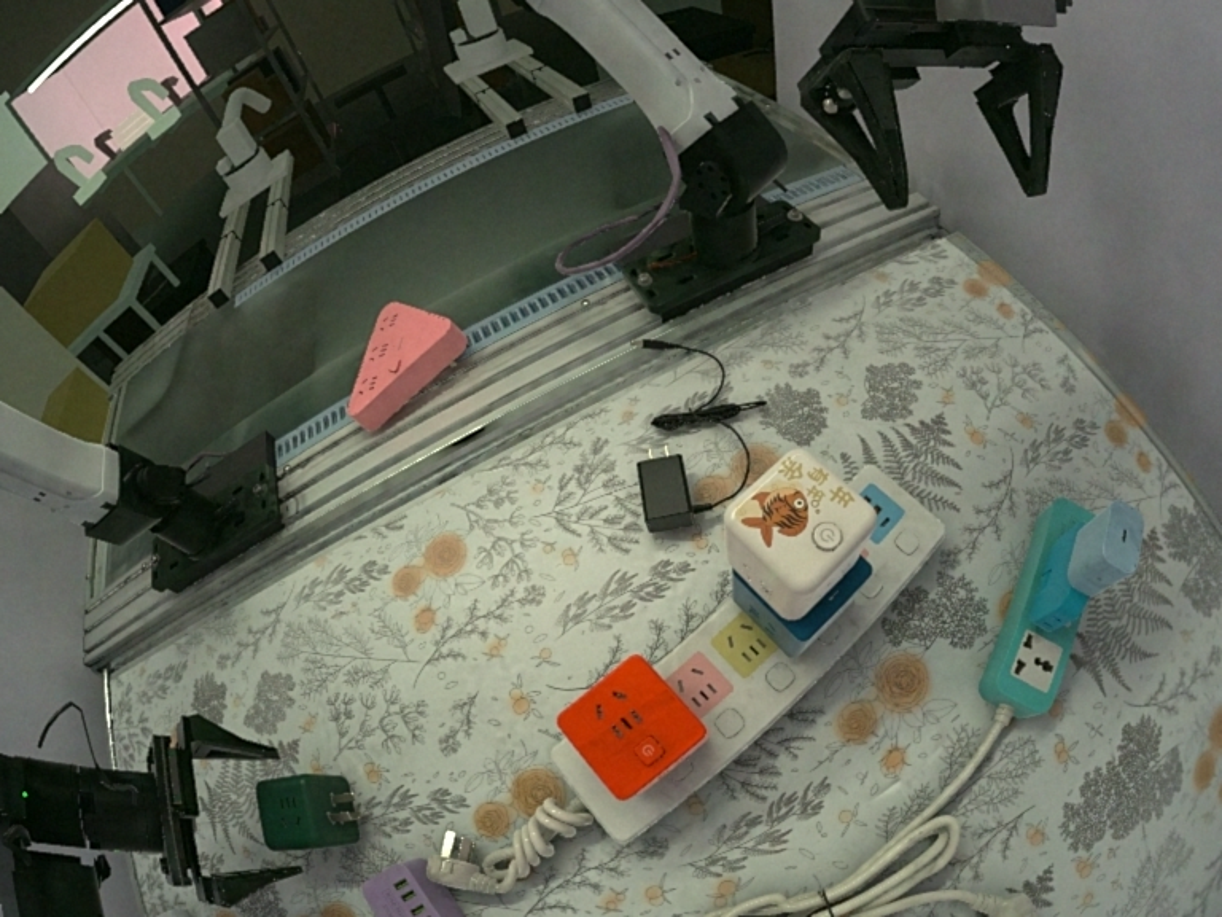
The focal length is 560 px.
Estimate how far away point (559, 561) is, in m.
0.42
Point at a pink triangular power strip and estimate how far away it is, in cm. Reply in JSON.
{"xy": [409, 339], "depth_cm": 51.1}
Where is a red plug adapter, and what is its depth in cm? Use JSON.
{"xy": [629, 734], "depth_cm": 26.2}
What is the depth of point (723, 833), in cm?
29.7
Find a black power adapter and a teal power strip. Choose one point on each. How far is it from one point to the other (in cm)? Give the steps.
Black power adapter: at (665, 489), depth ~ 39.8 cm
Teal power strip: at (1023, 680), depth ~ 27.0 cm
Difference in the image plane ~ 25.7 cm
Depth difference = 39.8 - 27.0 = 12.8 cm
Distance = sqrt(difference in the image plane**2 + depth difference**2) = sqrt(25.7**2 + 12.8**2) = 28.7 cm
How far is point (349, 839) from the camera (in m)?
0.31
